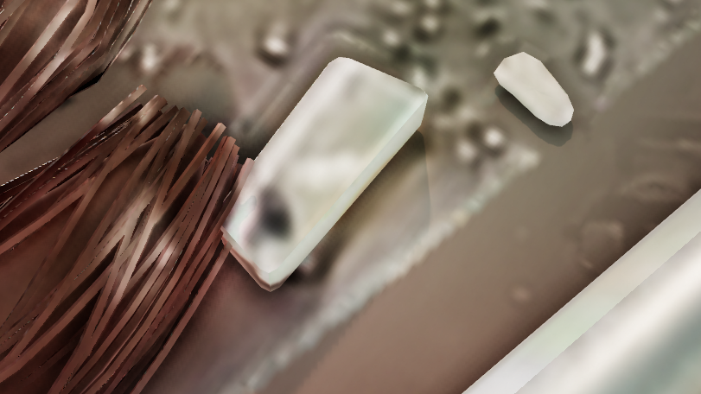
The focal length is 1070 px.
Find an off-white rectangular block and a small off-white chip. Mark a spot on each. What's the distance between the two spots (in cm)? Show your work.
Off-white rectangular block: at (345, 133), depth ≈ 14.7 cm
Small off-white chip: at (538, 96), depth ≈ 15.8 cm
Offset in the image plane ≈ 2.9 cm
Depth offset = 15.8 - 14.7 = 1.1 cm
Distance = √(offset in the image plane² + depth offset²) = √(2.9² + 1.1²) = 3.1 cm
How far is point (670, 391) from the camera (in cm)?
11.4
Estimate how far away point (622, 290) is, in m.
0.123
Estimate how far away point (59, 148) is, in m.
0.156
